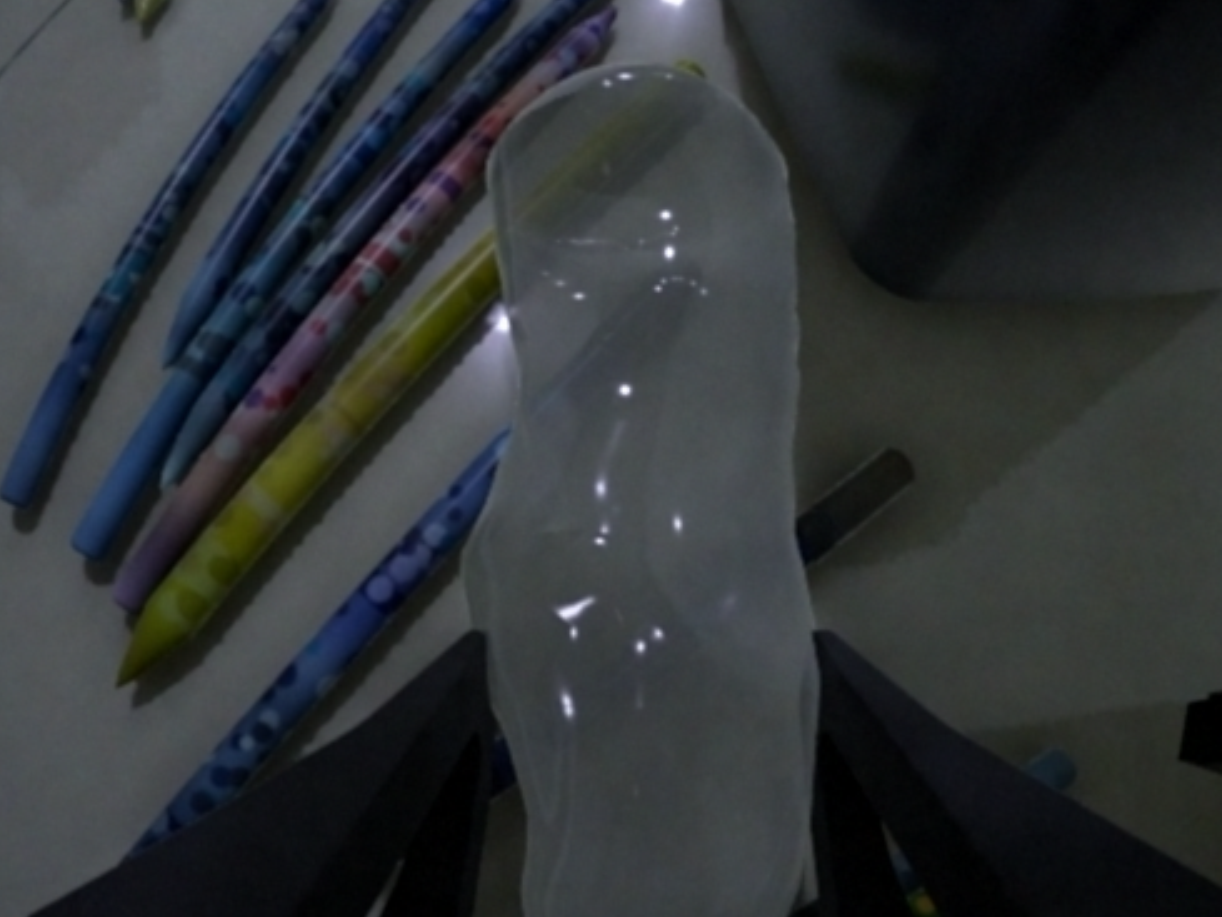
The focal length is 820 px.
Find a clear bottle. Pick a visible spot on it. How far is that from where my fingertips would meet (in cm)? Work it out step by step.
Where the fingertips would meet: at (650, 664), depth ≈ 11.4 cm
Clear bottle: at (685, 890), depth ≈ 9.0 cm
Ahead = object depth - fingertip depth = 9.0 - 11.4 = -2.4 cm
Right of the fingertips ≈ 0.3 cm
Down from the fingertips ≈ 2.3 cm
Straight-line distance = √(ahead² + right² + down²) = √((-2.4)² + 0.3² + 2.3²) = 3.3 cm
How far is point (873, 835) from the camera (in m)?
0.093
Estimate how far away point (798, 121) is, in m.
0.168
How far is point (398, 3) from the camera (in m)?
0.175
